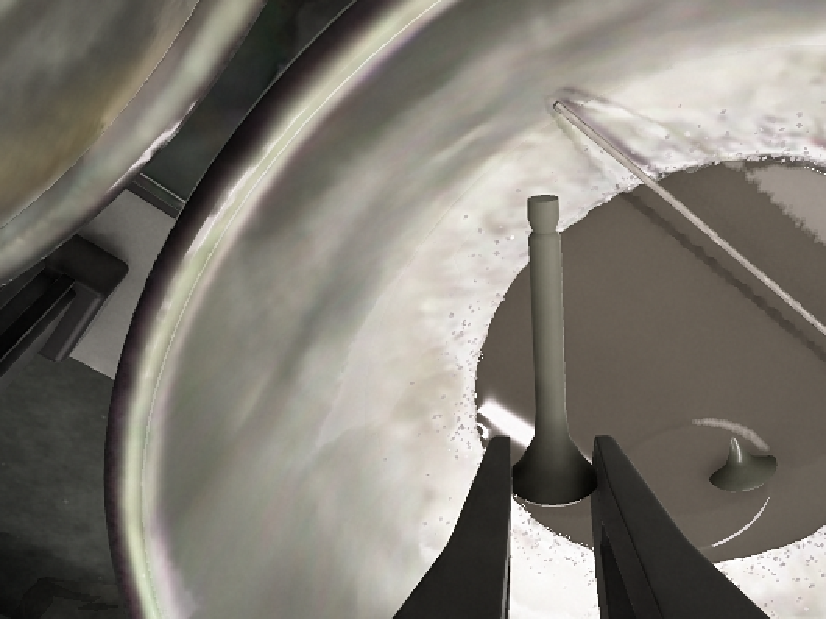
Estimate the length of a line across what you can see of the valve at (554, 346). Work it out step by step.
Physical span: about 5.0 cm
Edge pixels: (554, 196), (554, 506)
Span in the image = 506 - 196 = 310 px
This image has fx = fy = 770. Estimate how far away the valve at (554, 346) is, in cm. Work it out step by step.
Depth = focal length * physical span / span in the image = 770 * 5.0 / 310 = 12.4 cm
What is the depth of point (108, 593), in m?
1.50
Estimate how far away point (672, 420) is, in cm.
25.2
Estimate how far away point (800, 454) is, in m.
0.26
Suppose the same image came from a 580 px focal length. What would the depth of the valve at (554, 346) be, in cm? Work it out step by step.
Depth = focal length * physical span / span in the image = 580 * 5.0 / 310 = 9.4 cm
